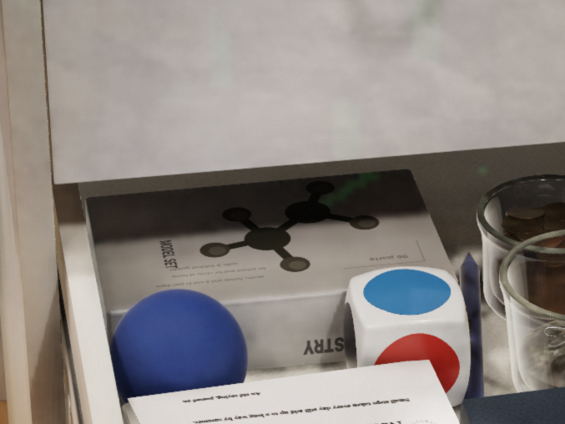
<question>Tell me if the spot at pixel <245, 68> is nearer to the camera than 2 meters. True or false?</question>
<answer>True.</answer>
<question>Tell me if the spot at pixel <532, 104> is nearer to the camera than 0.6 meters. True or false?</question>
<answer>False.</answer>
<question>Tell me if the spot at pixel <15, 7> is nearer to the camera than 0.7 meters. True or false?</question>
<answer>False.</answer>
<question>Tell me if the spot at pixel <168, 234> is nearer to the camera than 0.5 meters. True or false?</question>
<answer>False.</answer>
